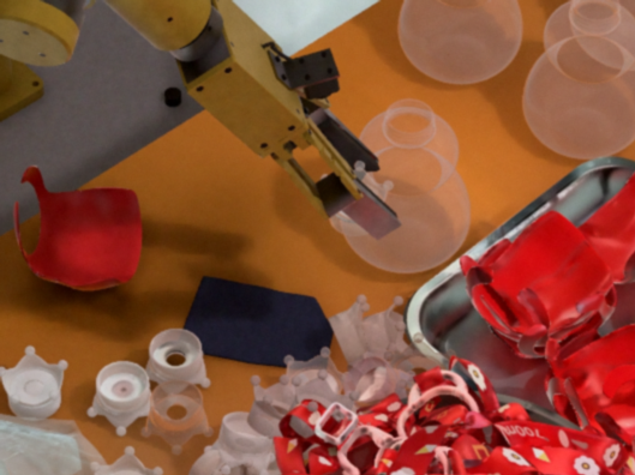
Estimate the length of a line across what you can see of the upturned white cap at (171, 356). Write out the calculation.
Real span ≈ 3.9 cm
Endpoints: (148, 355), (202, 358)
Span in the image = √((202 - 148)² + (358 - 355)²) = 54 px
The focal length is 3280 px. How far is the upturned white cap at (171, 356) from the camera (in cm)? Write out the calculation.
Distance from the camera = focal length × real span / span in the image = 3280 × 3.9 / 54 = 236.9 cm
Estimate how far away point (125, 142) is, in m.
2.955
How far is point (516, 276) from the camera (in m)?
2.467
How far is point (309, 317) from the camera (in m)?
2.476
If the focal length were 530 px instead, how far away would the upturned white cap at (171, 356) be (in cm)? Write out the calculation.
Distance from the camera = focal length × real span / span in the image = 530 × 3.9 / 54 = 38.3 cm
